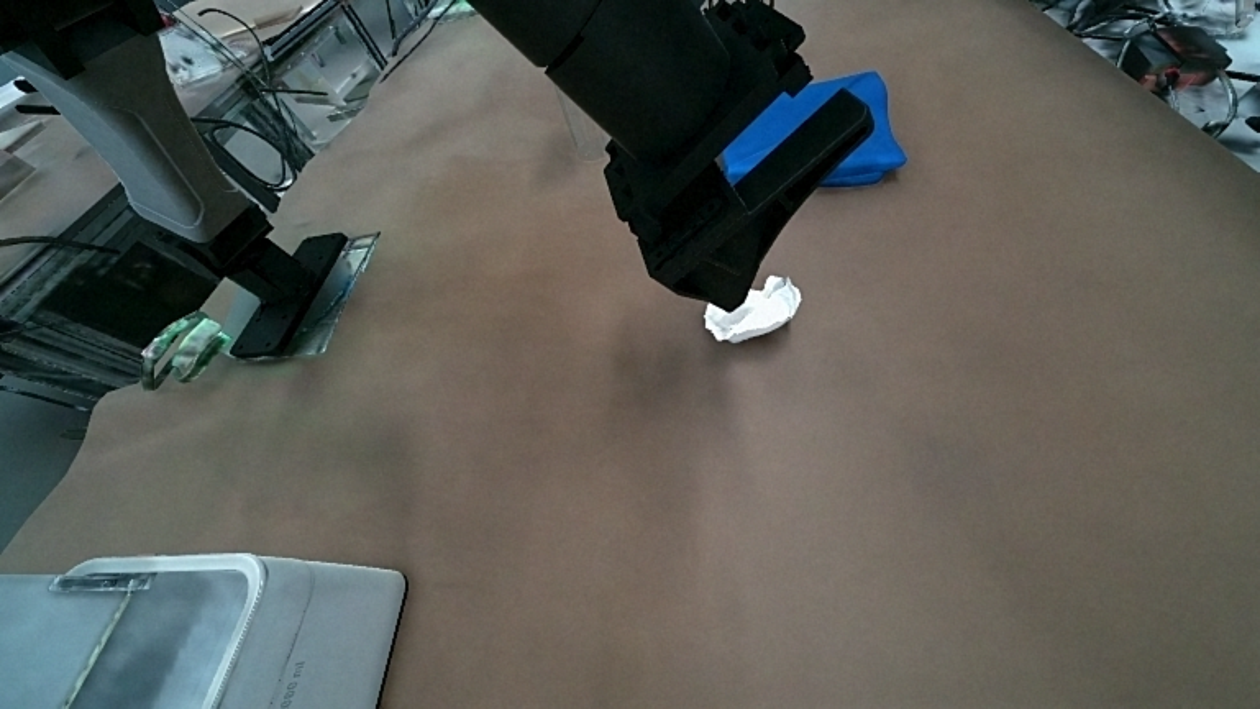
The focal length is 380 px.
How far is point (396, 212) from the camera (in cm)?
56.7
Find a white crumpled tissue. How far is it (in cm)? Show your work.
Pixel: (776, 307)
Edge pixels: (712, 330), (798, 290)
Span in the image = sqrt((798 - 712)^2 + (330 - 290)^2) = 95 px
Physical span: about 7.8 cm
Depth = focal length * physical span / span in the image = 380 * 7.8 / 95 = 31.2 cm
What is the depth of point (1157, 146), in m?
0.366
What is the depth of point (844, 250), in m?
0.375
